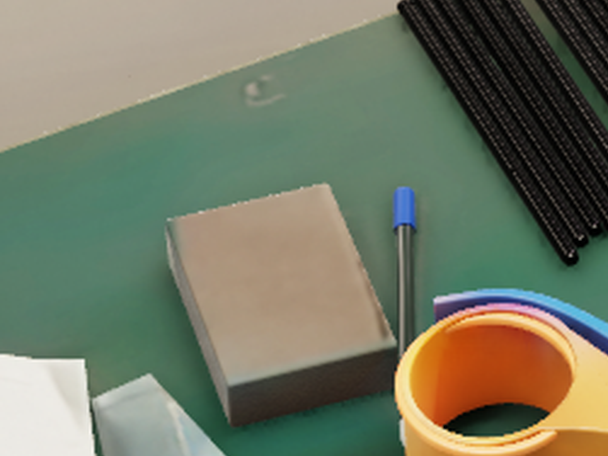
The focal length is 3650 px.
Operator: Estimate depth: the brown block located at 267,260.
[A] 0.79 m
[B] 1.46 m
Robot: [B] 1.46 m
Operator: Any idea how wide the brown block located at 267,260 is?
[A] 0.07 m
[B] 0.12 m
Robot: [A] 0.07 m
